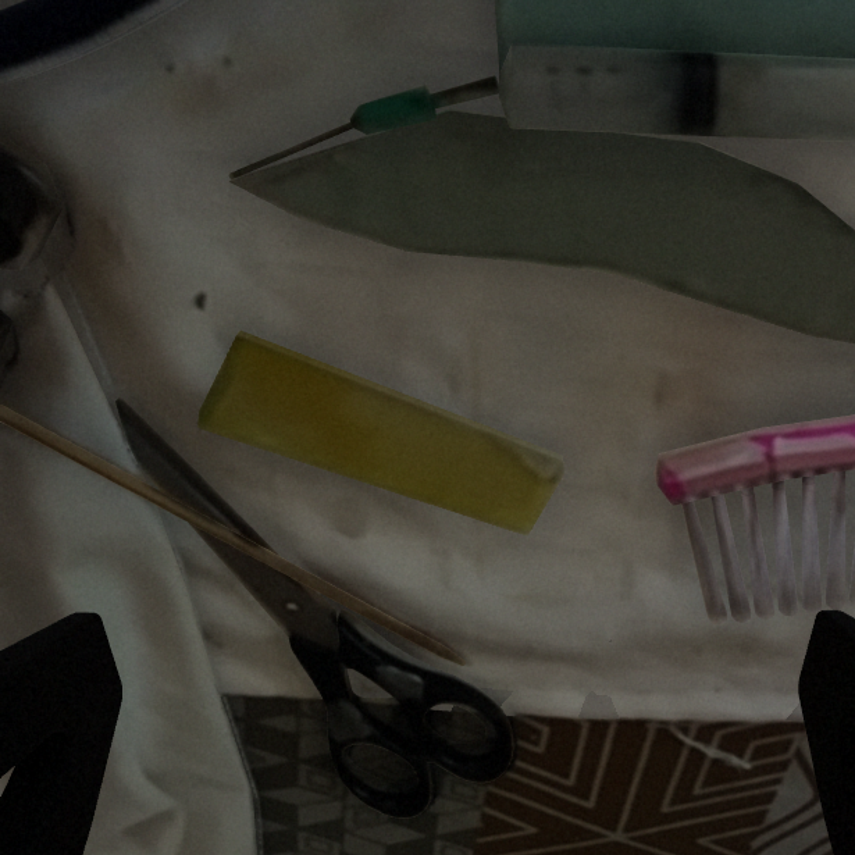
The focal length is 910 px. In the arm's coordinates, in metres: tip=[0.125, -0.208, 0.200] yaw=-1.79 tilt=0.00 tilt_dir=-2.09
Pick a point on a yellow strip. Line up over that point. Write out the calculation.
Yellow strip: at (428, 453)
Going straight down, the gripper lands at: (475, 291)
Offset right in the picture ≈ -0.013 m
Offset up in the picture ≈ -0.044 m
Picture right, in the arm's axes = (cos(yaw), sin(yaw)) = (cos(-1.79), sin(-1.79)) = (-0.217, -0.976)
Picture up, in the arm's axes = (-sin(yaw), cos(yaw)) = (0.976, -0.217)
Move = offset right × picture right + offset up × picture up = -0.013 × (-0.217, -0.976) + (-0.044) × (0.976, -0.217) = (-0.040, 0.022) m
New position = tip + move = (0.125, -0.208) + (-0.040, 0.022) = (0.085, -0.186) m
Distance to move = √((-0.040)² + 0.022²) = 0.046 m
Lined up already (within 0.02 m)? 0.046 ≥ 0.02, so no
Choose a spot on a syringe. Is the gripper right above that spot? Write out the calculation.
Syringe: at (811, 114)
Going straight down, the gripper lands at: (475, 291)
Offset right in the picture ≈ 0.070 m
Offset up in the picture ≈ 0.046 m
Picture right, in the arm's axes = (cos(yaw), sin(yaw)) = (cos(-1.79), sin(-1.79)) = (-0.217, -0.976)
Picture up, in the arm's axes = (-sin(yaw), cos(yaw)) = (0.976, -0.217)
Move = offset right × picture right + offset up × picture up = 0.070 × (-0.217, -0.976) + 0.046 × (0.976, -0.217) = (0.030, -0.078) m
New position = tip + move = (0.125, -0.208) + (0.030, -0.078) = (0.155, -0.286) m
Distance to move = √(0.030² + (-0.078)²) = 0.084 m
Lined up (within 0.02 m)? 0.084 ≥ 0.02, so no
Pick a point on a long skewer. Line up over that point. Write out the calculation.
Long skewer: at (157, 495)
Going straight down, the gripper lands at: (475, 291)
Offset right in the picture ≈ -0.084 m
Offset up in the picture ≈ -0.051 m
Picture right, in the arm's axes = (cos(yaw), sin(yaw)) = (cos(-1.79), sin(-1.79)) = (-0.217, -0.976)
Picture up, in the arm's axes = (-sin(yaw), cos(yaw)) = (0.976, -0.217)
Move = offset right × picture right + offset up × picture up = -0.084 × (-0.217, -0.976) + (-0.051) × (0.976, -0.217) = (-0.032, 0.093) m
New position = tip + move = (0.125, -0.208) + (-0.032, 0.093) = (0.093, -0.115) m
Distance to move = √((-0.032)² + 0.093²) = 0.098 m
Lined up already (within 0.02 m)? 0.098 ≥ 0.02, so no
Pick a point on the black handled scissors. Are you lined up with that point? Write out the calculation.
Black handled scissors: at (296, 606)
Going straight down, the gripper lands at: (475, 291)
Offset right in the picture ≈ -0.054 m
Offset up in the picture ≈ -0.097 m
Picture right, in the arm's axes = (cos(yaw), sin(yaw)) = (cos(-1.79), sin(-1.79)) = (-0.217, -0.976)
Picture up, in the arm's axes = (-sin(yaw), cos(yaw)) = (0.976, -0.217)
Move = offset right × picture right + offset up × picture up = -0.054 × (-0.217, -0.976) + (-0.097) × (0.976, -0.217) = (-0.083, 0.074) m
New position = tip + move = (0.125, -0.208) + (-0.083, 0.074) = (0.042, -0.134) m
Distance to move = √((-0.083)² + 0.074²) = 0.111 m
Lined up (within 0.02 m)? 0.111 ≥ 0.02, so no
